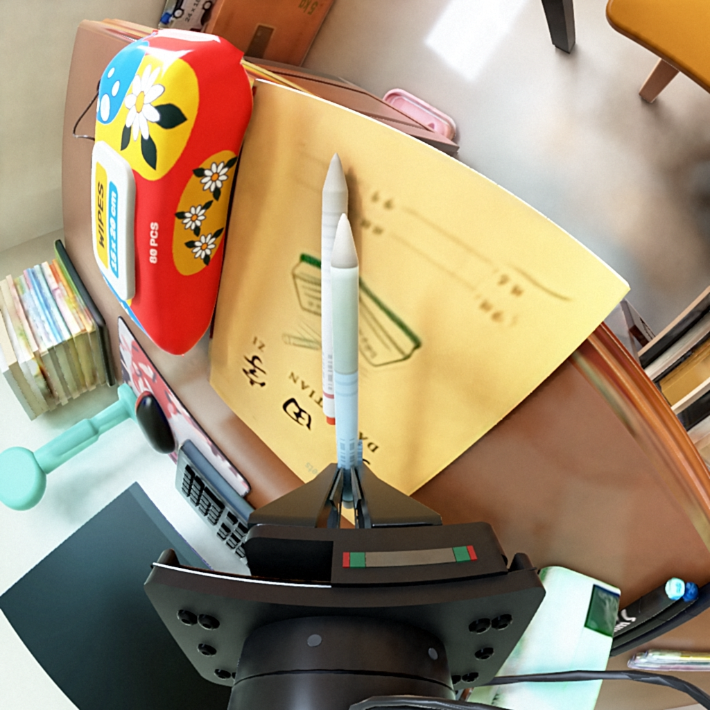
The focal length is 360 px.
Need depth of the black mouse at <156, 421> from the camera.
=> 413 mm
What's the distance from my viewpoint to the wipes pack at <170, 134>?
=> 121 mm
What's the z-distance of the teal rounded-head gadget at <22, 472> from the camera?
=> 334 mm
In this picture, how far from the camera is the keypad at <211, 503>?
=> 409 mm
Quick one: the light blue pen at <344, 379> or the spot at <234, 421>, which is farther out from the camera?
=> the spot at <234, 421>
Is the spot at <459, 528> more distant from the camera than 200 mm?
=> nope
